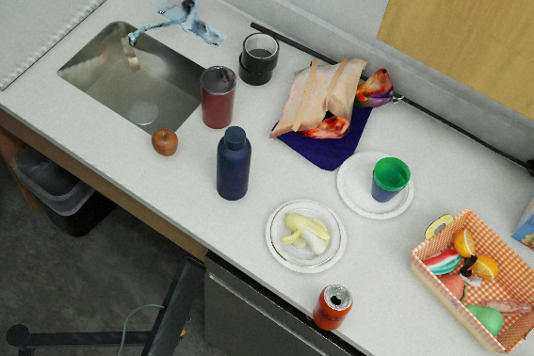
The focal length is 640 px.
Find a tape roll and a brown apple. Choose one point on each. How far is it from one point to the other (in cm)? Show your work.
Tape roll: pixel (264, 39), depth ≈ 159.0 cm
Brown apple: pixel (162, 144), depth ≈ 147.1 cm
Difference across the image ≈ 36.3 cm
Depth difference = 159.0 - 147.1 = 11.9 cm
Distance = √(difference across the image² + depth difference²) = √(36.3² + 11.9²) = 38.2 cm
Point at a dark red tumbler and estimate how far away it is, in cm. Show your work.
Pixel: (220, 104)
Edge pixels: (218, 65), (218, 129)
Size in pixels = 129 - 65 = 64 px
Physical size ≈ 15.8 cm
Distance from the camera = focal length · physical size / size in pixels = 640 · 15.8 / 64 = 158.0 cm
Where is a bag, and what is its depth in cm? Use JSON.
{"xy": [337, 90], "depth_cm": 155.4}
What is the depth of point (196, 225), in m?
1.428
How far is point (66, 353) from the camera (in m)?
2.141
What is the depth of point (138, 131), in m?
1.547
